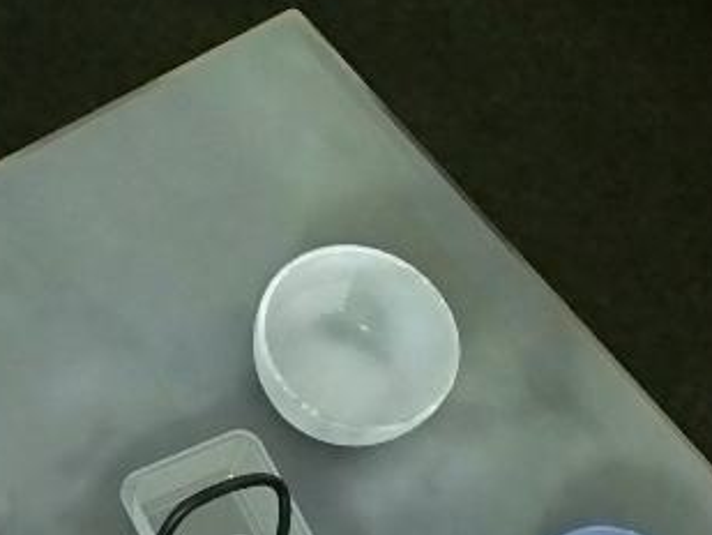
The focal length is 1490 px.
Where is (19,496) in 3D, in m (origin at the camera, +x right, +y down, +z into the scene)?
(-0.224, 0.154, 1.019)

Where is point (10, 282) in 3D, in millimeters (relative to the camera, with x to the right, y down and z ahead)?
(-246, 11, 1094)

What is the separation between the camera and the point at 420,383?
3.639 ft

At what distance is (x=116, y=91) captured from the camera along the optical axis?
2.113 metres

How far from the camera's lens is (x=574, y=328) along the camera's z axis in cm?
120.5

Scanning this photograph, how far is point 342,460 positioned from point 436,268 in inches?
7.48

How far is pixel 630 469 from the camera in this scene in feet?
3.785

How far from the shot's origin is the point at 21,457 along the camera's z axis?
3.387 feet

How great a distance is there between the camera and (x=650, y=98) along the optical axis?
7.812ft

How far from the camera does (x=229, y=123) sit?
121.3 cm

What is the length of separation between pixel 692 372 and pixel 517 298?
101.1 centimetres

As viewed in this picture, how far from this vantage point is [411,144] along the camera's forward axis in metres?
1.252

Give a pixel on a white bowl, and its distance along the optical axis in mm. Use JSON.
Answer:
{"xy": [395, 353], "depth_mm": 1134}

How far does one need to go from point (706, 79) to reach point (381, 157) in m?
1.339
